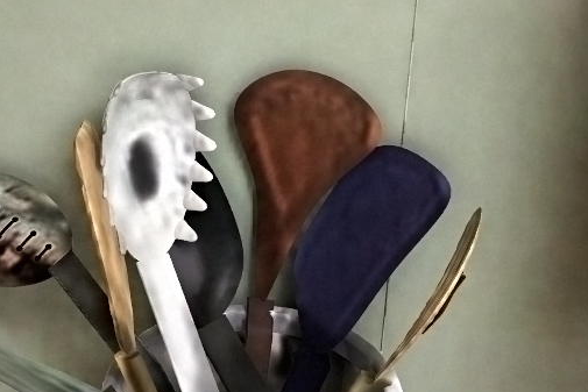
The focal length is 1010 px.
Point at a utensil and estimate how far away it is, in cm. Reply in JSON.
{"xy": [160, 116], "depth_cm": 48.1}
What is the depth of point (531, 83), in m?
0.474
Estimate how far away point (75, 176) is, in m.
0.528
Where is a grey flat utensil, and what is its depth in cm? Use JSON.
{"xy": [30, 379], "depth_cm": 39.7}
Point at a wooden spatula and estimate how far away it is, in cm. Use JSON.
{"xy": [117, 291], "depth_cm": 45.2}
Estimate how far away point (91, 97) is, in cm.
50.7
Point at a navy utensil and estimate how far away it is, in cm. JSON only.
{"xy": [326, 278], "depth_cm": 50.8}
